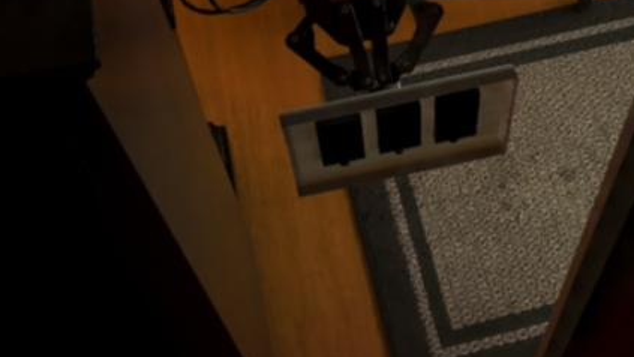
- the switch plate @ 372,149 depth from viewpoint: 860 millimeters
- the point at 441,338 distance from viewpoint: 1943 millimeters
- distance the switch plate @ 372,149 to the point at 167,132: 325 millimeters
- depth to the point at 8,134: 810 millimeters
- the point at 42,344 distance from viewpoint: 1237 millimeters
